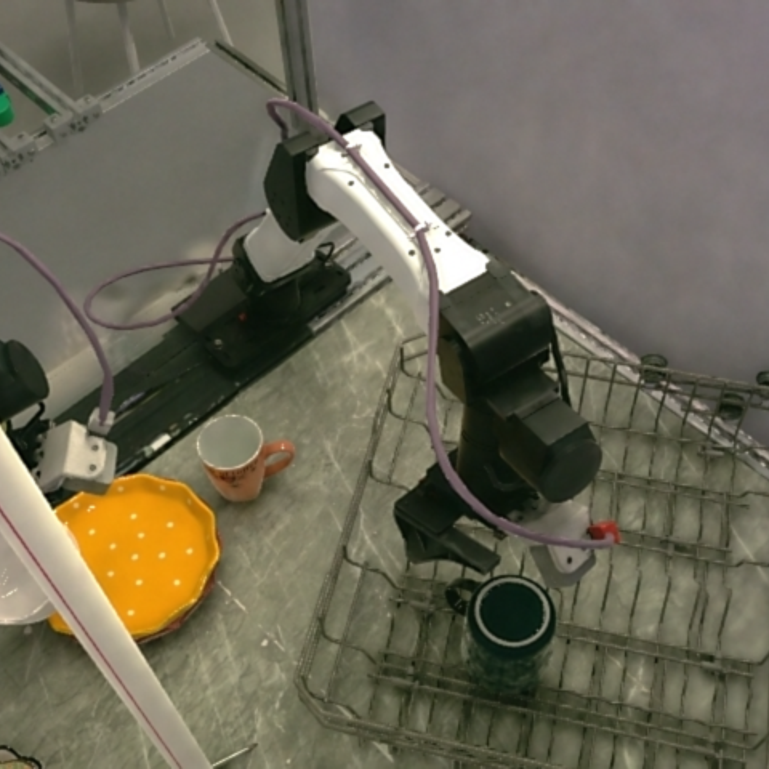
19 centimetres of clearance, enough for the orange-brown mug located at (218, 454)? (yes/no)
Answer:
yes
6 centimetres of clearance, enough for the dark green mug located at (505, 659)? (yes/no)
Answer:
no
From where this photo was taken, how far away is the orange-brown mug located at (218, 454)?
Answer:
That's 118.4 centimetres.
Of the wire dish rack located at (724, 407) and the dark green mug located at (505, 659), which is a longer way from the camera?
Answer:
The wire dish rack is the more distant one.
